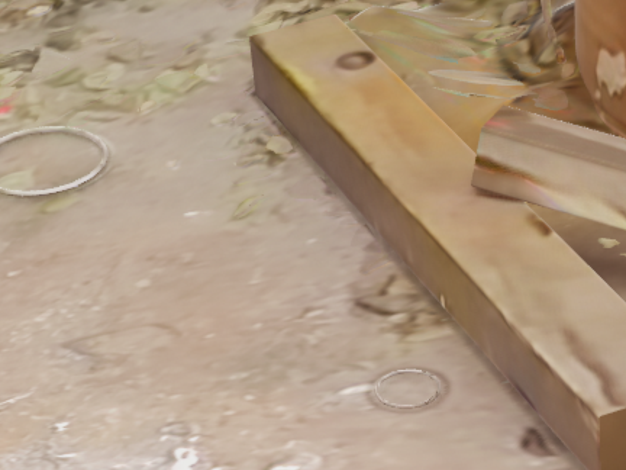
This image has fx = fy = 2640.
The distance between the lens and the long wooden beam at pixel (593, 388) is 7 ft.
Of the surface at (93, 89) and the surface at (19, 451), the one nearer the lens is the surface at (19, 451).
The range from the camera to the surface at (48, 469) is 8 ft.
